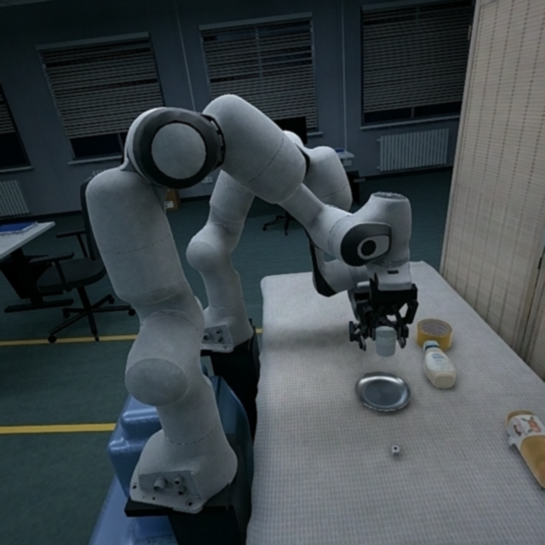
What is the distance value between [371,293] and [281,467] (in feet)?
1.381

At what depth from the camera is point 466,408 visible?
88.7 cm

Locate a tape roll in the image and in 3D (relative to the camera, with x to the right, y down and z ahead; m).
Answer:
(438, 333), at (0.510, 0.187, 1.144)

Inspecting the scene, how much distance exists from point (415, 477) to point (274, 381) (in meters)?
0.423

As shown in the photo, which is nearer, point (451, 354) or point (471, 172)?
point (451, 354)

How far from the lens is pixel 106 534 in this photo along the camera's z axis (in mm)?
1147

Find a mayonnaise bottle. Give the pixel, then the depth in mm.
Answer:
[441,373], 937 mm

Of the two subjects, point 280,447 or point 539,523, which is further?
point 280,447

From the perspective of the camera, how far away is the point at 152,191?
0.543 meters

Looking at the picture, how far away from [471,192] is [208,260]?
97.7 cm

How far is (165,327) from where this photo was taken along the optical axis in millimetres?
601

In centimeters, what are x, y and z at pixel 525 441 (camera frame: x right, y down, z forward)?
(50.2, 33.5, 73.7)

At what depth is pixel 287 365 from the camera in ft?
3.602

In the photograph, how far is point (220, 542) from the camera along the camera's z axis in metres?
0.793

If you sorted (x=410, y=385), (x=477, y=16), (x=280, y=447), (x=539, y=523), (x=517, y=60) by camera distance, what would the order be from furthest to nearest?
(x=477, y=16) > (x=517, y=60) > (x=410, y=385) > (x=280, y=447) > (x=539, y=523)

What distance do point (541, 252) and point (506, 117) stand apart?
0.416 m

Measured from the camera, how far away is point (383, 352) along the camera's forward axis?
0.878 meters

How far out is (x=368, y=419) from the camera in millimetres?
889

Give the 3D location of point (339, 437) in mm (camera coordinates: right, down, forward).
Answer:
(153, 378, 852)

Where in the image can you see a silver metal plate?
(381, 388)
